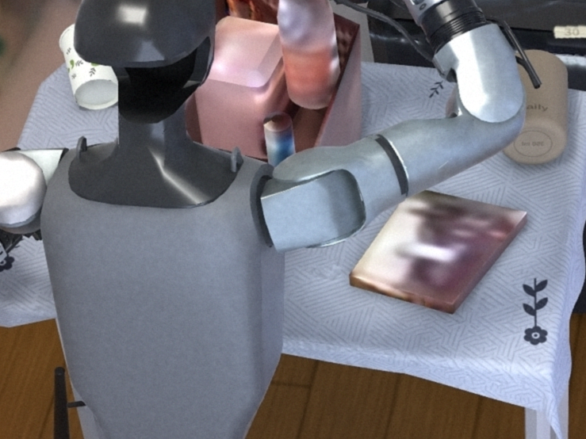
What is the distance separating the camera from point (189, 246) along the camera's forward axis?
6.764 feet

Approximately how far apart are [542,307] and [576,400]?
891 mm

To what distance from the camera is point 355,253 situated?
2446 mm

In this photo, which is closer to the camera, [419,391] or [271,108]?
[271,108]

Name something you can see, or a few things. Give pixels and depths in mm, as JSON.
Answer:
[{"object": "flat box", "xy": [413, 246], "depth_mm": 2421}]

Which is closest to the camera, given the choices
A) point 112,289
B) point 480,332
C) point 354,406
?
point 112,289

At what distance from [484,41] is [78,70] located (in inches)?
24.24

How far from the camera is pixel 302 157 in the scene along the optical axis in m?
2.09

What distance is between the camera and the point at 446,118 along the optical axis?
2.12 metres

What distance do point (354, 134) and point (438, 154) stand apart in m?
0.45

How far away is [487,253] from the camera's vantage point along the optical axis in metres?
2.41

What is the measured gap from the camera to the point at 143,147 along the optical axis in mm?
2055

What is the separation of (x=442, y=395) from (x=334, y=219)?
1.23m

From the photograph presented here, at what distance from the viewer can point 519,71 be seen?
2505 millimetres

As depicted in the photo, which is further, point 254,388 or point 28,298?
point 28,298

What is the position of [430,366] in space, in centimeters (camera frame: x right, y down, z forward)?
(13.8, 14.8, 234.9)

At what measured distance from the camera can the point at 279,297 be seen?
2174 mm

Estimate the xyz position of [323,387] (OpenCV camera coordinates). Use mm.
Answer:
(44, 238, 3291)
